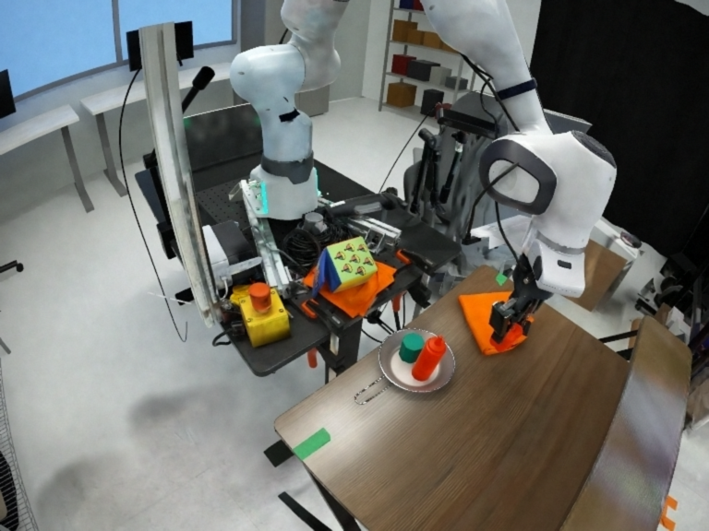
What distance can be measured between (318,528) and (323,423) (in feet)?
1.394

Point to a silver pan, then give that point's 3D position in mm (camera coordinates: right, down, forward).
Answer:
(394, 363), at (71, 173, 605)

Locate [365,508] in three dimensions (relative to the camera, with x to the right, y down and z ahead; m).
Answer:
(0.015, 0.335, 0.408)

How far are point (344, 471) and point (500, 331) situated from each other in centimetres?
31.3

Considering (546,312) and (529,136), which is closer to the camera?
(529,136)

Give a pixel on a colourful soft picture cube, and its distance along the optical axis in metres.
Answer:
(350, 261), 0.641 metres

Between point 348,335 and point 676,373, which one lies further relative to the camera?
point 348,335

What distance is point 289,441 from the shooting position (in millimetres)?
480

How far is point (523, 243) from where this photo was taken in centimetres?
45.3

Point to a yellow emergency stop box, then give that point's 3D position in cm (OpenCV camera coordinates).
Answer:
(258,305), at (-16.2, 6.7, 57.5)

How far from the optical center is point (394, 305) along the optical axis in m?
0.903

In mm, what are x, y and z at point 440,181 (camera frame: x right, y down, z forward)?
(276, -270, 1088)

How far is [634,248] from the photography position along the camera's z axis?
1528 mm

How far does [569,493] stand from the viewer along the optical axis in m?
0.411

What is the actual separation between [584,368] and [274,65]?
854mm

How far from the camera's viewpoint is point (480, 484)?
437 mm

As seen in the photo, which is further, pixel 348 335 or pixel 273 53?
pixel 348 335

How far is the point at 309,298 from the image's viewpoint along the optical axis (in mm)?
690

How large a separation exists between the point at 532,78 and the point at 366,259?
1.388 feet

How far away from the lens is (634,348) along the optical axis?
49.1 cm
